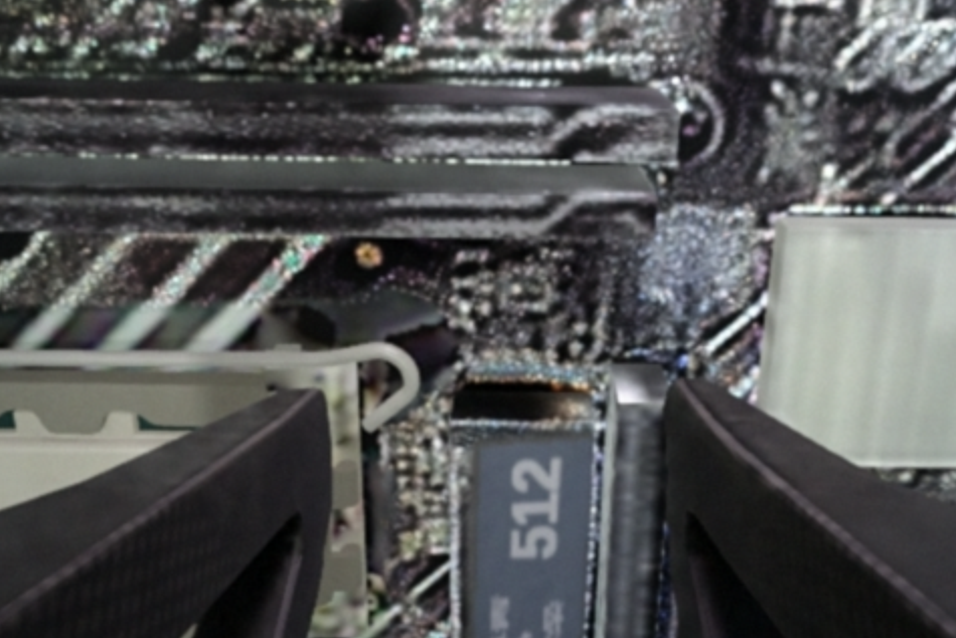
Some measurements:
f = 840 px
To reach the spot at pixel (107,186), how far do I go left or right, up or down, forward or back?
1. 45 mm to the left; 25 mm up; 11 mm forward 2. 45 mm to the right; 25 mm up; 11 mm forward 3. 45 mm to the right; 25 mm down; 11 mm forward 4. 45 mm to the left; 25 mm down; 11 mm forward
1. 45 mm to the left; 25 mm up; 11 mm forward
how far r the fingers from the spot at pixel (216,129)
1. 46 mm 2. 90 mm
1. 46 mm
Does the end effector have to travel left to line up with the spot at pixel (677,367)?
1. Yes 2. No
2. No
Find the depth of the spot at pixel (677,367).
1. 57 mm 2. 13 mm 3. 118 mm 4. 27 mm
3. 118 mm
